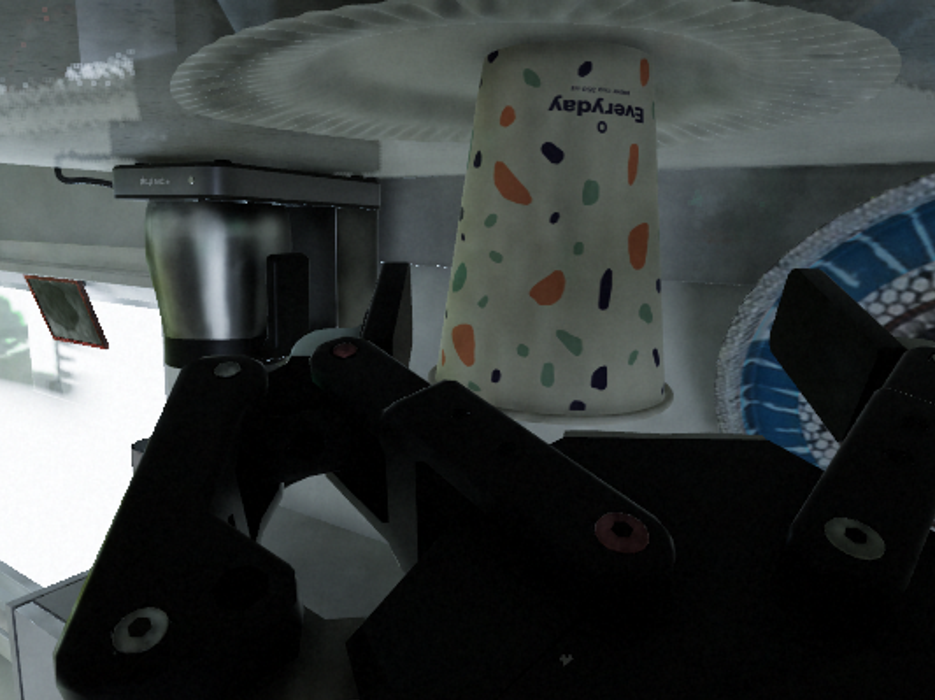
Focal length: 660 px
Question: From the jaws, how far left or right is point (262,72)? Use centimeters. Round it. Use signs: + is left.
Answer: +9

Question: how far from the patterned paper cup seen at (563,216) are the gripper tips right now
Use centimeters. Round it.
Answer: 4

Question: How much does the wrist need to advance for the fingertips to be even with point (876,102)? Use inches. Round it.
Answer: 6

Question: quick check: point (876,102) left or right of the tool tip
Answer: right

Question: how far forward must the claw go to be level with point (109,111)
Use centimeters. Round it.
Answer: 22

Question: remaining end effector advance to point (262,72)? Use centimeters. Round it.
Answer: 6

